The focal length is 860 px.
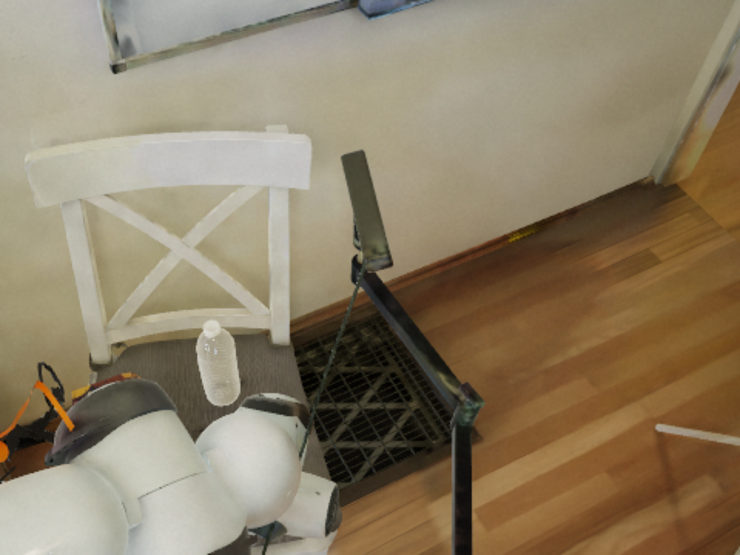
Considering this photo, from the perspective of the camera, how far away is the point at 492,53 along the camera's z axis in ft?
6.02

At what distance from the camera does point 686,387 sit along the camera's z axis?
2.21m

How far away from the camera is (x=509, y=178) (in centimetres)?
224.8

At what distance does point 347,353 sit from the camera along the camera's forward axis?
2.19 metres

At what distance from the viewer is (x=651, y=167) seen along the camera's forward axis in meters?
2.63

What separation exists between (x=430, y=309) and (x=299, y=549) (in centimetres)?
100.4

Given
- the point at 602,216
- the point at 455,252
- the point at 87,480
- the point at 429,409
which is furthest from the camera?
the point at 602,216

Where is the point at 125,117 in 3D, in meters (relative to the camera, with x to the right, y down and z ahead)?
(-0.415, -0.271, 1.442)

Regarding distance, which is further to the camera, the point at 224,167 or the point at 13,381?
the point at 13,381

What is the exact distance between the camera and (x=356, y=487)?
6.405 ft

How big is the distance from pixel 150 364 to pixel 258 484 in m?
0.84

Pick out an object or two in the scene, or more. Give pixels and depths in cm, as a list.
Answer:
- empty clear plastic bottle [228,387]: 145.7 cm
- white chair [287,161]: 133.4 cm

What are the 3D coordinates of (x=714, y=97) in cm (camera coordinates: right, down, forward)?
(93.4, -48.8, 239.1)

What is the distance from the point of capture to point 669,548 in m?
1.94

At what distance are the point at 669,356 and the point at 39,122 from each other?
1647mm

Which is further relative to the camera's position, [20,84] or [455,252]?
[455,252]

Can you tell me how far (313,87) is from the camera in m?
1.63

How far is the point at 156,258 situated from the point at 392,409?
27.44 inches
